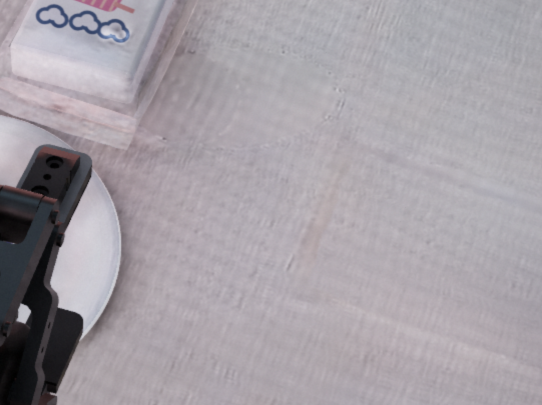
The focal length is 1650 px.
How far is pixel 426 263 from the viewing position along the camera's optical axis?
3.090ft

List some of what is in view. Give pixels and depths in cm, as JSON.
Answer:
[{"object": "white packet", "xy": [109, 42], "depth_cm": 96.6}]

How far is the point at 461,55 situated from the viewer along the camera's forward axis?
3.362 ft

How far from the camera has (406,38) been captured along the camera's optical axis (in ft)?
3.364

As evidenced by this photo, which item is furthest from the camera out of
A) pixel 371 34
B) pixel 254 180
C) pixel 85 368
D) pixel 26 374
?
pixel 371 34

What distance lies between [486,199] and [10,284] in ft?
1.577

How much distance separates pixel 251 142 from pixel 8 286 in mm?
447

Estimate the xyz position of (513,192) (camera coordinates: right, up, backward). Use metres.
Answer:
(0.142, 0.006, -0.974)

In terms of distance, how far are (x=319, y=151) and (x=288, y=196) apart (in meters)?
0.037

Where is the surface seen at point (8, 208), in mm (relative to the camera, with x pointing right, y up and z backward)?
(-89, -2, -559)

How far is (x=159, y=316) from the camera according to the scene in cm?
90.8

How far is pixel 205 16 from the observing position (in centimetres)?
101.8

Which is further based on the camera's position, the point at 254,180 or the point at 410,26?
the point at 410,26

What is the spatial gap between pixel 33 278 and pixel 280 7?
19.13 inches

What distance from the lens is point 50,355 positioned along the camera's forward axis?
2.171 ft

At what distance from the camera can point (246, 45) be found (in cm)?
101.0

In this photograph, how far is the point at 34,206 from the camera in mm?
559

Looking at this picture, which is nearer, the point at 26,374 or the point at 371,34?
the point at 26,374
